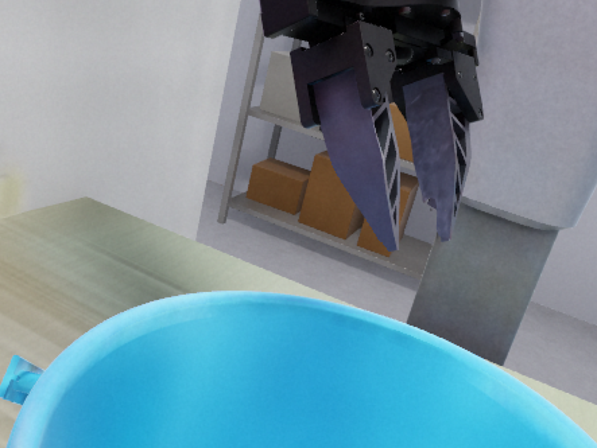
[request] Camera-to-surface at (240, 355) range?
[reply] 293 mm
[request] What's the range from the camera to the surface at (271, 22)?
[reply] 233 mm
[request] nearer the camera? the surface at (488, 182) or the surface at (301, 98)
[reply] The surface at (301, 98)
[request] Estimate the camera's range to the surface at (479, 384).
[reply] 275 mm
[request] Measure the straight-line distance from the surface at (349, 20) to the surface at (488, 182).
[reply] 428 mm
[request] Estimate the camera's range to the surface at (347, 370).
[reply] 302 mm
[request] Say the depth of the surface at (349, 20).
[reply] 243 mm
